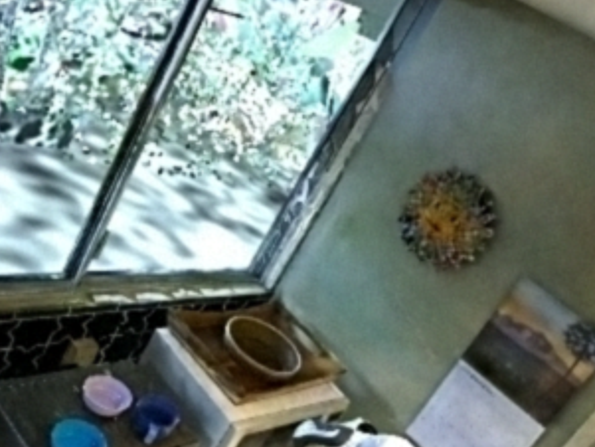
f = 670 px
Estimate how far the hanging wall calendar at (497, 398) lies from the blue round container at (155, 412) in the physical scene.
A) 0.97 m
B) 1.64 m
C) 0.58 m
A
Please compute the straight-line distance between the spot at (560, 56) and the wicker basket at (259, 355).
A) 1.19 m
B) 1.94 m
A
Find the depth of the wicker basket at (259, 355).
A) 1.24 m
B) 5.16 m
C) 3.21 m
D) 2.00 m
D
What's the length of the vector from the spot at (167, 382) to the spot at (424, 32)?
A) 2.12 m
B) 1.30 m
B
